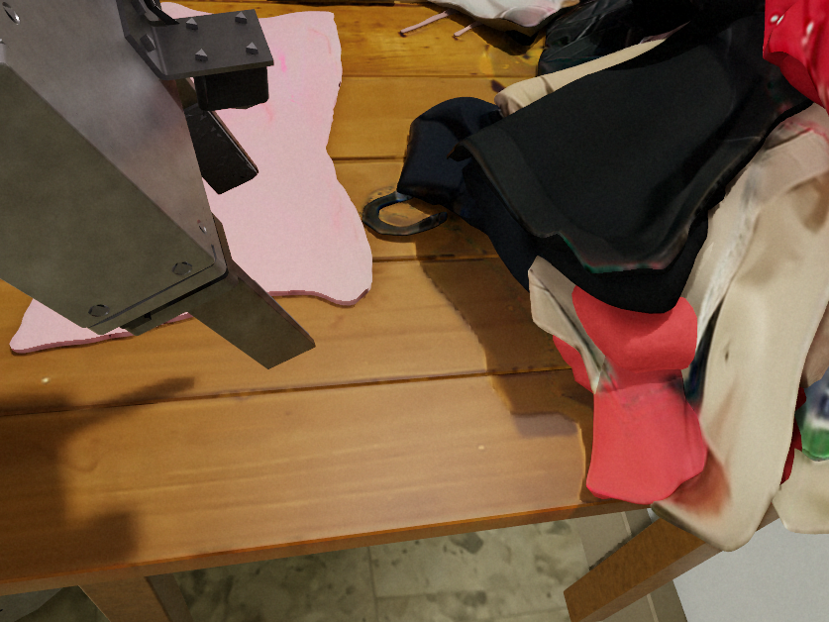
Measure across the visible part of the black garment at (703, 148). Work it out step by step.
True size: about 16.7 cm
Edges: (534, 242), (803, 94)
Apparent size = sqrt((803 - 534)^2 + (242 - 94)^2) = 307 px
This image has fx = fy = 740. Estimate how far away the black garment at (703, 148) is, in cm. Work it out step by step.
Distance from the camera = focal length * true size / apparent size = 740 * 16.7 / 307 = 40.3 cm
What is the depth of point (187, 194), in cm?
20.3
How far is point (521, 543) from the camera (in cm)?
124.9
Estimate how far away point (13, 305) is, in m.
0.461
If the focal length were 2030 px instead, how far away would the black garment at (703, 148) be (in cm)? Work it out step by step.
Distance from the camera = focal length * true size / apparent size = 2030 * 16.7 / 307 = 110.4 cm
